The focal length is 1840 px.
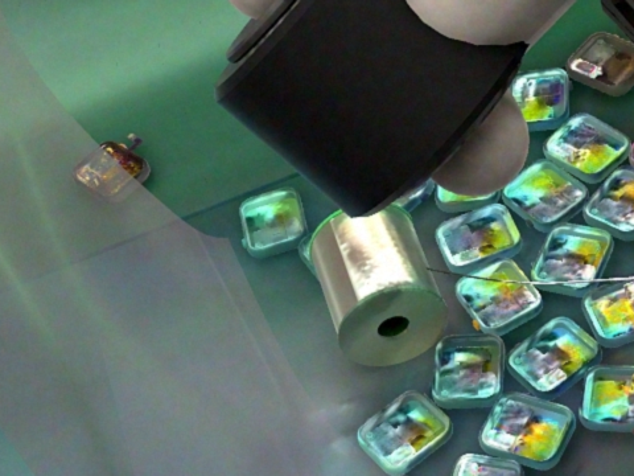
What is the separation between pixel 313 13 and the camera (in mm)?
530

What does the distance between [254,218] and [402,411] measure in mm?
175

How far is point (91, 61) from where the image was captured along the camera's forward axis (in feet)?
4.003

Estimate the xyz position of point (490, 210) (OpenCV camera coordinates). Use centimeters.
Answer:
(9.8, -1.5, 103.9)

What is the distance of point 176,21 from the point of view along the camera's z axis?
4.016ft

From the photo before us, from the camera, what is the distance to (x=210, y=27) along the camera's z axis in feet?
3.976

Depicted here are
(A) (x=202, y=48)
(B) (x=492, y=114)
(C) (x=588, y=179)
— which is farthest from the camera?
(A) (x=202, y=48)

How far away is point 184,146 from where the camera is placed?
45.14 inches

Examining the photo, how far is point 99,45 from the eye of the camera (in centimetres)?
122.8

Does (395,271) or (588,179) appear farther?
(588,179)

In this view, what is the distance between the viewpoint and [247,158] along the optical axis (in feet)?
3.694

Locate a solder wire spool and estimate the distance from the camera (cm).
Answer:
(381, 265), 96.3 cm

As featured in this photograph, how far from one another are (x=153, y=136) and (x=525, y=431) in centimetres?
34.5

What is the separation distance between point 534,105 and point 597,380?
0.201 m

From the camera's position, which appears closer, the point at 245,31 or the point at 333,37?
the point at 333,37

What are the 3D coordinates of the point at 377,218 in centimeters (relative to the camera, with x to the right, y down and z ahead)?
(3.2, -1.0, 98.7)

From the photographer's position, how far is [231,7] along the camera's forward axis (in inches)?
48.00
